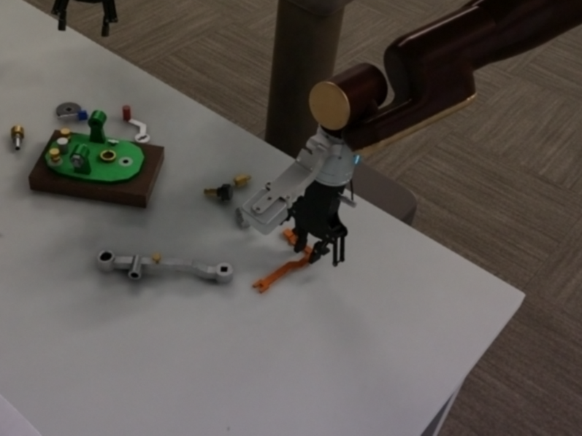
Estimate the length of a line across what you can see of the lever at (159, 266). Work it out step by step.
True span ~ 18.2 cm
Edge pixels: (97, 262), (232, 272)
Span in pixels = sqrt((232 - 97)**2 + (272 - 262)**2) = 135 px
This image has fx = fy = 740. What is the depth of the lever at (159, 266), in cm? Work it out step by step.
Distance = focal length * true span / span in pixels = 740 * 18.2 / 135 = 99.8 cm
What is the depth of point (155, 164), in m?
1.14
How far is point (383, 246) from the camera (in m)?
1.08
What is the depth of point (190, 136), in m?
1.24
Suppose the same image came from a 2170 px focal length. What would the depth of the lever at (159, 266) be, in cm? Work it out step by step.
Distance = focal length * true span / span in pixels = 2170 * 18.2 / 135 = 292.5 cm
